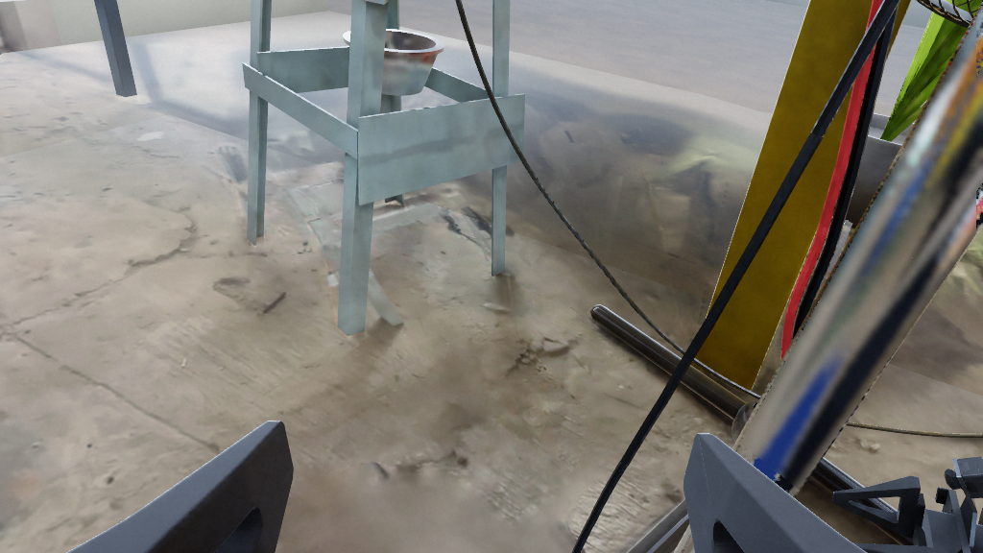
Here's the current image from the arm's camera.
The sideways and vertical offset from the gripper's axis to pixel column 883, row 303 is 148 mm right and 36 mm down.
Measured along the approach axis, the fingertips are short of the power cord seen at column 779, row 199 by 185 mm.
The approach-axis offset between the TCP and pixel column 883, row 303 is 110 mm.
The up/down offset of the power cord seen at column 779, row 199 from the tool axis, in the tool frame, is 23 mm down.
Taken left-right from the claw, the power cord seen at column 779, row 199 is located 137 mm right.
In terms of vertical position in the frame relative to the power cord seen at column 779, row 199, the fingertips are further down.
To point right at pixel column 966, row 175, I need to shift 156 mm right and 17 mm up.
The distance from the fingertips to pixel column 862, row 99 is 295 mm.
